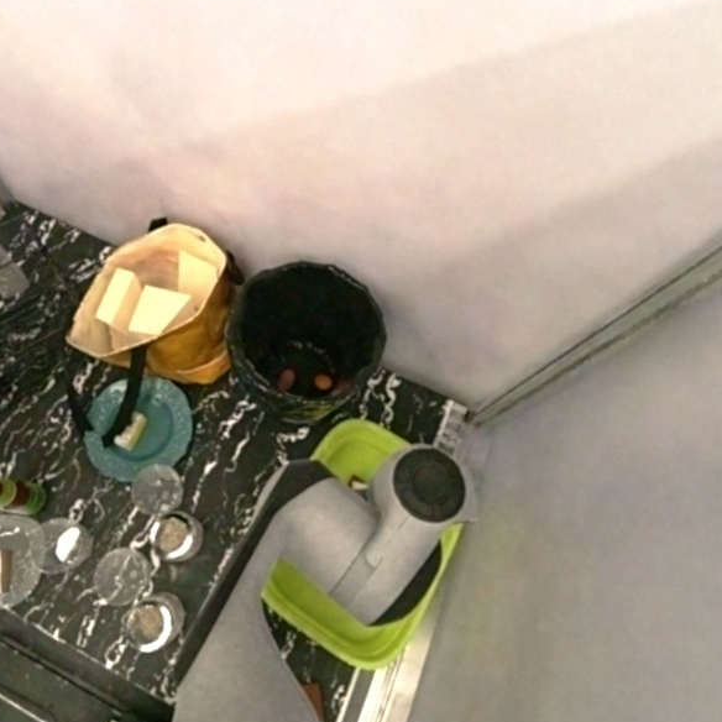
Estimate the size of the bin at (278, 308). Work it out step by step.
Real size ~ 26.1 cm
Opposite edges: (237, 379), (369, 291)
Apparent size = sqrt((369 - 237)**2 + (379 - 291)**2) = 159 px
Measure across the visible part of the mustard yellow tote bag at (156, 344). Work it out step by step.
Real size ~ 27.3 cm
Opposite edges: (97, 275), (189, 383)
Apparent size = sqrt((189 - 97)**2 + (383 - 275)**2) = 142 px
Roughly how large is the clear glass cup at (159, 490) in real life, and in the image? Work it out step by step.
Real size ~ 9.0 cm
Opposite edges: (131, 490), (182, 490)
Apparent size = 182 - 131 = 51 px
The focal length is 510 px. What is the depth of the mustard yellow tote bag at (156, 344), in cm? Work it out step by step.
Depth = focal length * real size / apparent size = 510 * 27.3 / 142 = 98.0 cm
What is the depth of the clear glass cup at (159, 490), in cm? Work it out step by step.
Depth = focal length * real size / apparent size = 510 * 9.0 / 51 = 90.0 cm
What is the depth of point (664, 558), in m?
0.456
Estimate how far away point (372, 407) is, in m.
1.054
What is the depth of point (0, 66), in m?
0.805
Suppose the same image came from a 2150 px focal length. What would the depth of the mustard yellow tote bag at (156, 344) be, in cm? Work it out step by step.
Depth = focal length * real size / apparent size = 2150 * 27.3 / 142 = 413.3 cm
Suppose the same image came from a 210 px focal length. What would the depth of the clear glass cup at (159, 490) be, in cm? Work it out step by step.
Depth = focal length * real size / apparent size = 210 * 9.0 / 51 = 37.1 cm
